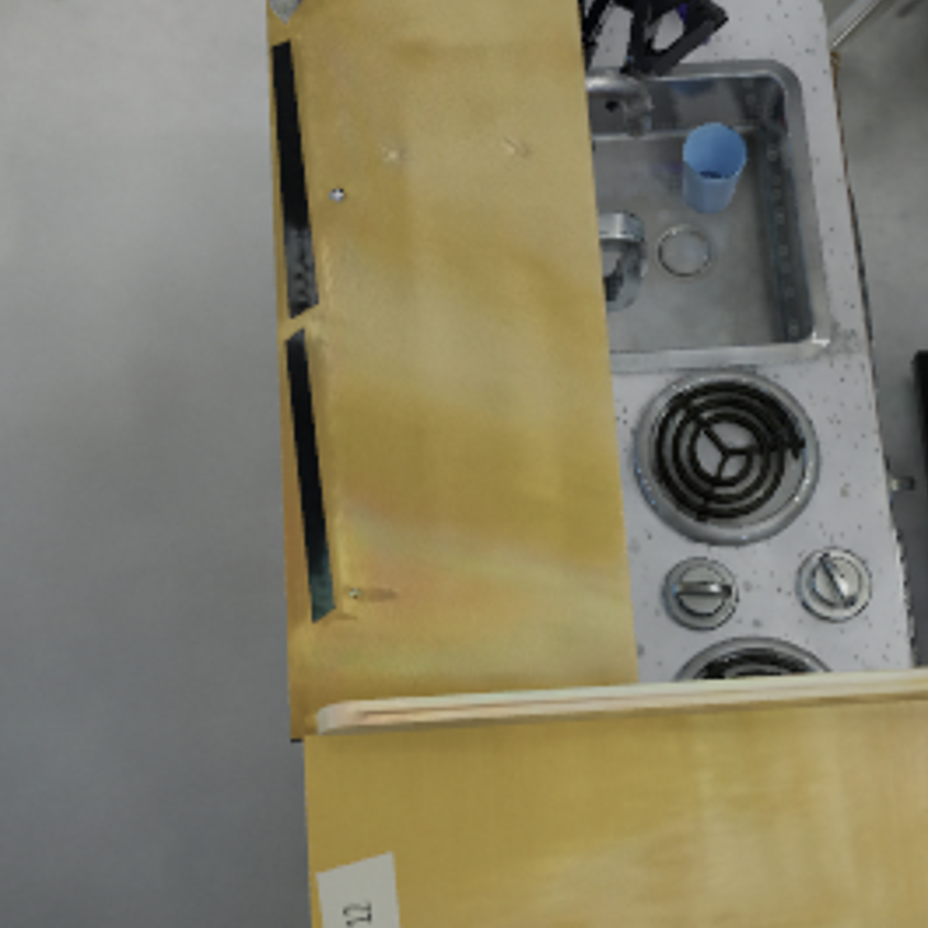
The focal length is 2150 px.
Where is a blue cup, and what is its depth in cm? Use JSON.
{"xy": [719, 176], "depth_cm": 169.9}
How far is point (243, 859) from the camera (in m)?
2.009
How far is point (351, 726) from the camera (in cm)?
101.2
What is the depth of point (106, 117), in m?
2.269
